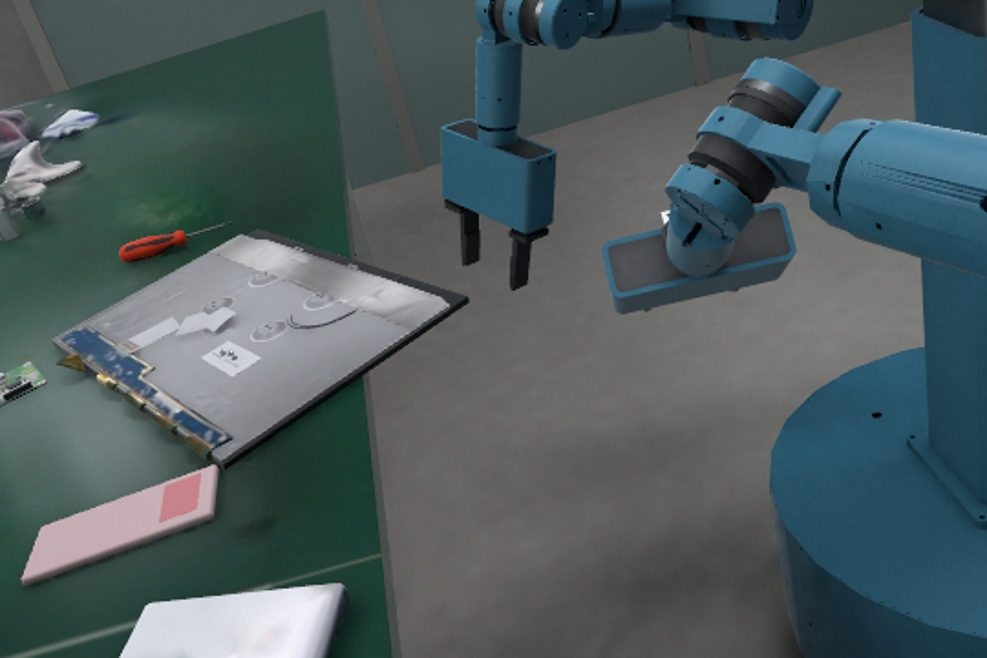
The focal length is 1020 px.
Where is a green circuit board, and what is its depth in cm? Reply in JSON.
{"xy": [0, 395], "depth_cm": 107.3}
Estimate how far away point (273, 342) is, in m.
0.99
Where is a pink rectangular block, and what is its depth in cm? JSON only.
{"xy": [117, 520], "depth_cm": 80.3}
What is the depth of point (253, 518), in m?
0.77
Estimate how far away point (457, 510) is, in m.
1.89
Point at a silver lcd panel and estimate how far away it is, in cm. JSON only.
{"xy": [271, 313], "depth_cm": 104.8}
